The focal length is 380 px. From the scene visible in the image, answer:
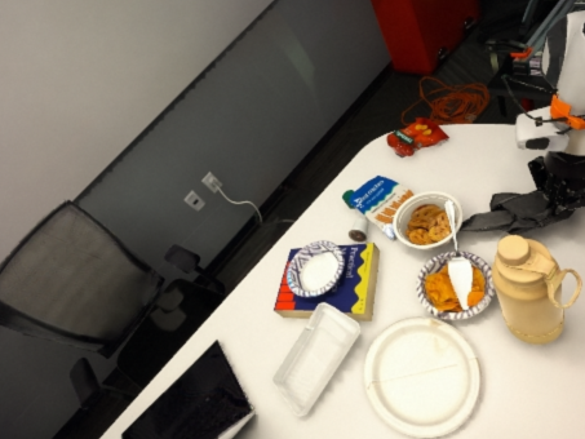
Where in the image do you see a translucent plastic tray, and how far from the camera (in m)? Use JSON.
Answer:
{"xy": [300, 364], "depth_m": 0.862}

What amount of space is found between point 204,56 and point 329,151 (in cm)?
96.4

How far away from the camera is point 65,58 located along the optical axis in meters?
1.54

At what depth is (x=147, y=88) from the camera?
175.8cm

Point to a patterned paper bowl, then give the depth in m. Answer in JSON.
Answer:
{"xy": [329, 264], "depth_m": 0.944}

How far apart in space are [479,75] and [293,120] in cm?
109.2

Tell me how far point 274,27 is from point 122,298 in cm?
154.2

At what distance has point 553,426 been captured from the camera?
23.58 inches

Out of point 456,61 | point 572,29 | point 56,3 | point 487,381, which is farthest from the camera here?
point 456,61

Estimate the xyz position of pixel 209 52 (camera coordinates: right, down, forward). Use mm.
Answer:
(-398, -806, 1858)

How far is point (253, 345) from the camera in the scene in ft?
3.22

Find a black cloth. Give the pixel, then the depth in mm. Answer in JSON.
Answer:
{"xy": [518, 207], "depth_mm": 754}

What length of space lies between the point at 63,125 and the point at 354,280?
142.8 cm

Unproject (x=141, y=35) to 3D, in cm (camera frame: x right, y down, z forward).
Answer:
(-65.0, -79.3, 166.6)

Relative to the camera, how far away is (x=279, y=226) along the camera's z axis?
2.30 m

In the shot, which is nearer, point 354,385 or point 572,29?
point 572,29

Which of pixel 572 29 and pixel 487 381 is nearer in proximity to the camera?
pixel 572 29

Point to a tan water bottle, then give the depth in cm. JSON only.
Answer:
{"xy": [530, 310], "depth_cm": 56.5}

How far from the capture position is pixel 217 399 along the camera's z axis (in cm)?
92.9

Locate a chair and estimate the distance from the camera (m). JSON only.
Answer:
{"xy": [53, 278], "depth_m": 1.527}

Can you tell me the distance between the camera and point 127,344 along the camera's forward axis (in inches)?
67.07

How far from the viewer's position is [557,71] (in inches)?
21.22

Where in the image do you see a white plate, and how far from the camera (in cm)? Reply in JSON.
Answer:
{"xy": [431, 369], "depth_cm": 73.4}
